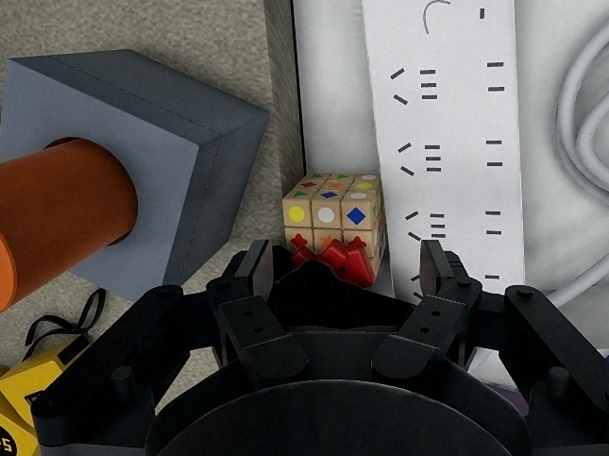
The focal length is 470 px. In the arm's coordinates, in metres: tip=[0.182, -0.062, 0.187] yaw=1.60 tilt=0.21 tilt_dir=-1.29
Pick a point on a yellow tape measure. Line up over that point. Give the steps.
Yellow tape measure: at (13, 382)
Going straight down, the gripper lands at: (385, 176)
Error right in the image ≈ -0.254 m
Error up in the image ≈ -0.148 m
Image right, in the arm's axes = (cos(yaw), sin(yaw)) = (cos(1.60), sin(1.60)) = (-0.029, 1.000)
Image up, in the arm's axes = (-sin(yaw), cos(yaw)) = (-1.000, -0.029)
Move = error right × image right + error up × image up = -0.254 × (-0.029, 1.000) + (-0.148) × (-1.000, -0.029) = (0.155, -0.250) m
Goal = tip + move = (0.182, -0.062) + (0.155, -0.250) = (0.337, -0.312) m
Distance to move = √(0.155² + (-0.250)²) = 0.294 m
Lined up before the move (within 0.02 m)? 0.294 ≥ 0.02, so no
